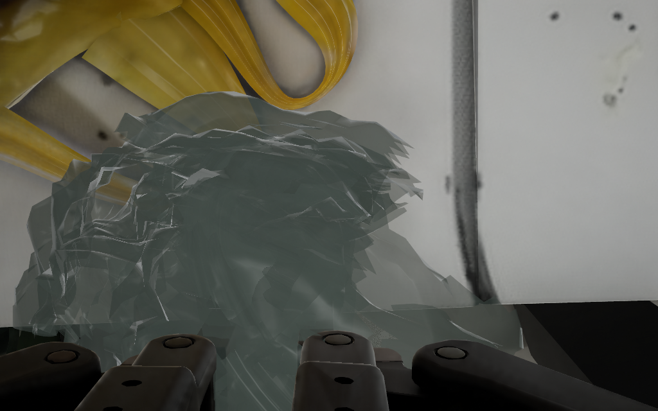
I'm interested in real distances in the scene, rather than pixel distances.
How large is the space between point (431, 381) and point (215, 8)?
8.85 inches

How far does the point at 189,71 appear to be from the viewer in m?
0.312

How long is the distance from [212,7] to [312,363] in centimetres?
23.1

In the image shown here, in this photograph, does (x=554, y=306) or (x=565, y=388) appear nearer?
(x=565, y=388)

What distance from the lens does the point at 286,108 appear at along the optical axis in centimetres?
32.5

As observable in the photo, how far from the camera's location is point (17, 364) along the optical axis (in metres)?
0.115

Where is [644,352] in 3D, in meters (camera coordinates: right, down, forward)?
(0.347, 0.162, 0.827)

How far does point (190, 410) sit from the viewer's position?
10.1cm

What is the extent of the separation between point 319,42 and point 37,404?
23.7 cm

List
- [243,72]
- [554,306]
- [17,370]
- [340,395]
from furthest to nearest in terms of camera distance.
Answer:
[554,306]
[243,72]
[17,370]
[340,395]

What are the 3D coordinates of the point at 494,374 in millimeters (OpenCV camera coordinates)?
(25, 25, 112)

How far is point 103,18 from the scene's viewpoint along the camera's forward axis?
0.300 metres

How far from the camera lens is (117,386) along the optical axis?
0.310ft

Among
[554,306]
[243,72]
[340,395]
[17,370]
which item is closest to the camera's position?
[340,395]

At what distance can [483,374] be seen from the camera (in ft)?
0.370

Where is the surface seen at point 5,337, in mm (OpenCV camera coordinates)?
(-434, 177, 1007)

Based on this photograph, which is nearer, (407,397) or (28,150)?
(407,397)

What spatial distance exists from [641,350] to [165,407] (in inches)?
33.13

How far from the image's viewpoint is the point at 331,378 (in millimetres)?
96

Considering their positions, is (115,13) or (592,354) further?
(592,354)

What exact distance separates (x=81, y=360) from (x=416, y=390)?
0.053 meters

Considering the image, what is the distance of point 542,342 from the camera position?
105.5 centimetres

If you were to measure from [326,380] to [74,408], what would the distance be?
0.045m
